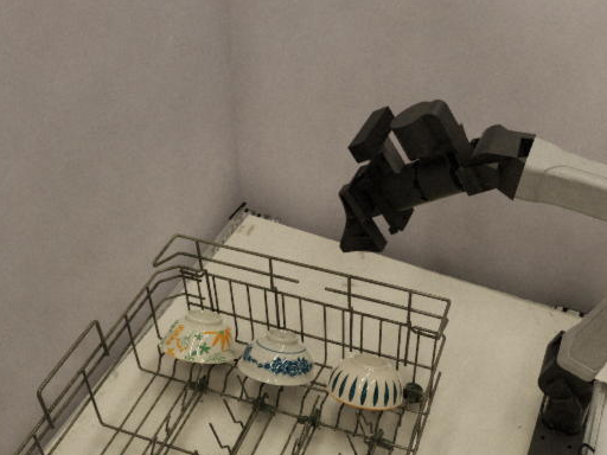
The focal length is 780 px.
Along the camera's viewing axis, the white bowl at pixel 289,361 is 3.7 ft out.
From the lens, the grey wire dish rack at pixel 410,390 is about 3.9 ft away.
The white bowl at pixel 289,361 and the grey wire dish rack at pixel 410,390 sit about 0.6 ft from each other.
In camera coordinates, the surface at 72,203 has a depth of 3.6 ft.
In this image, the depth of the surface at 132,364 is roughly 4.2 ft.
